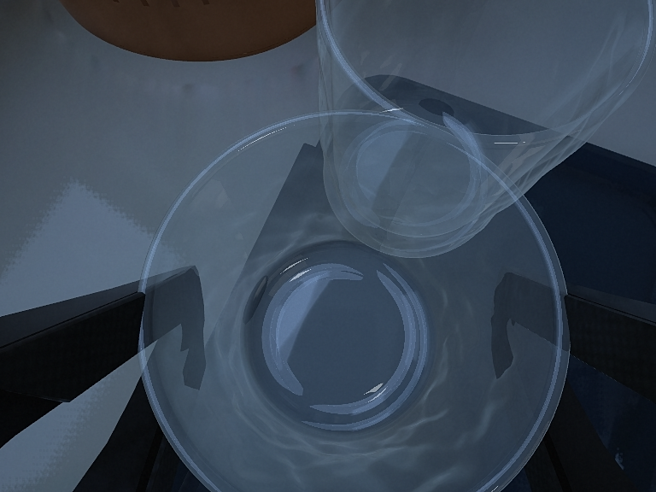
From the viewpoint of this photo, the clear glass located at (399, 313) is 14cm away.
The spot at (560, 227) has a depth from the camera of 17cm.
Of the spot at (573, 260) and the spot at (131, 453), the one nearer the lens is the spot at (131, 453).
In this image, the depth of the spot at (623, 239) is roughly 17cm.
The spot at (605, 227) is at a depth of 17cm.
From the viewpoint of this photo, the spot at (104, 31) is 19cm away.
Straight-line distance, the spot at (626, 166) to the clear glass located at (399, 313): 11cm.
